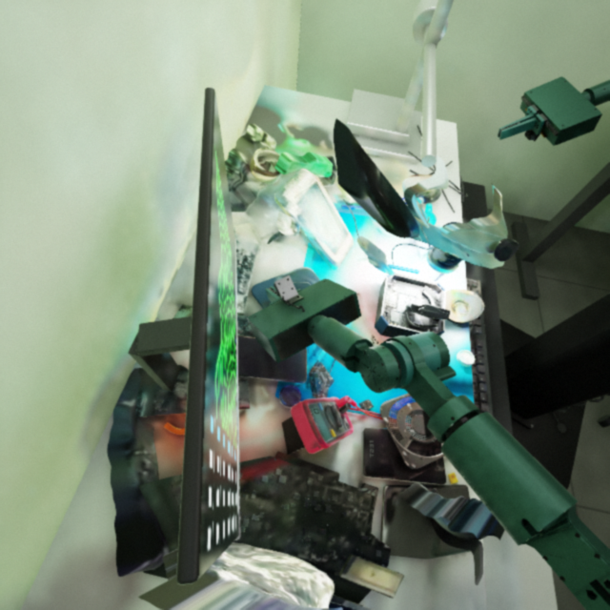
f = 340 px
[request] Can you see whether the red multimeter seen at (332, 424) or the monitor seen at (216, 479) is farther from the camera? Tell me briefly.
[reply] The red multimeter is more distant.
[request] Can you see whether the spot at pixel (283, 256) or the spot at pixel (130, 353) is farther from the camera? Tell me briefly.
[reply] The spot at pixel (283, 256) is more distant.
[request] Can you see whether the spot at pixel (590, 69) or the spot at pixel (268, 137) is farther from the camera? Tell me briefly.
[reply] The spot at pixel (590, 69) is more distant.
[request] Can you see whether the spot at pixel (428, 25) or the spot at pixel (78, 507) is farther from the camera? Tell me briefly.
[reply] The spot at pixel (428, 25) is more distant.
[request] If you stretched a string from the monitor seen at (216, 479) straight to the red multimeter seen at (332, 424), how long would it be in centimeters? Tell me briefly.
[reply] Close to 28 cm.
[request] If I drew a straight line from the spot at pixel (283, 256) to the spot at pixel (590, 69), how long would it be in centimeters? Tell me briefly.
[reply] About 158 cm apart.
